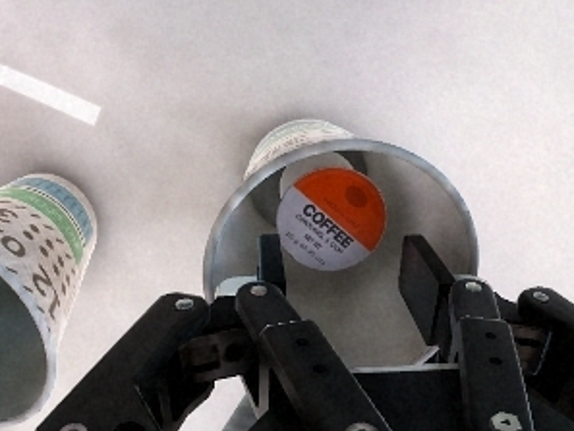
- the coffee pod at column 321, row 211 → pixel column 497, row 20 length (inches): 5.6
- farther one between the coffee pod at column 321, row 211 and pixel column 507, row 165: pixel column 507, row 165
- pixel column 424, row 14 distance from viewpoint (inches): 9.1
